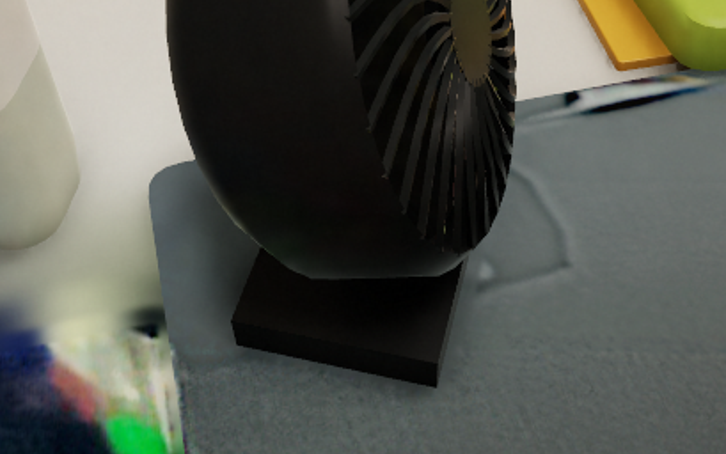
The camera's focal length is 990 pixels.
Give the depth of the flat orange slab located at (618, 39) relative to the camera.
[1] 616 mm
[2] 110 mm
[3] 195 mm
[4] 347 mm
4
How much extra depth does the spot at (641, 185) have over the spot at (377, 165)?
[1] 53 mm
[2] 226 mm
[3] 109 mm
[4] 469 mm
3
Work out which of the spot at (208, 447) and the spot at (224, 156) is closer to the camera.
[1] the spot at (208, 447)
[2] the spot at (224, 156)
2
